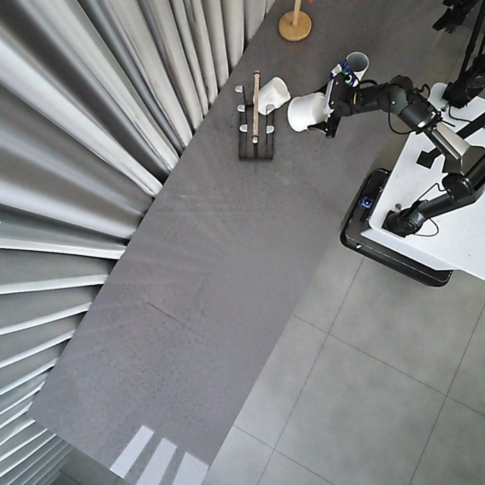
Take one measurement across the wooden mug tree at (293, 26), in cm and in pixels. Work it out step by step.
Actual span ≈ 13.3 cm
Endpoints: (284, 38), (305, 13)
Span in pixels = √((305 − 284)² + (38 − 13)²) = 33 px
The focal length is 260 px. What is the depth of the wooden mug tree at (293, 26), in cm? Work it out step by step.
Distance = focal length × actual span / span in pixels = 260 × 13.3 / 33 = 104.8 cm
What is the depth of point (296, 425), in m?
1.650
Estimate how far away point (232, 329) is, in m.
0.928
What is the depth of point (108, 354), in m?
0.943
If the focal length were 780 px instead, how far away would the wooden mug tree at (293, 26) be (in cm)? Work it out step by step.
Distance = focal length × actual span / span in pixels = 780 × 13.3 / 33 = 314.4 cm
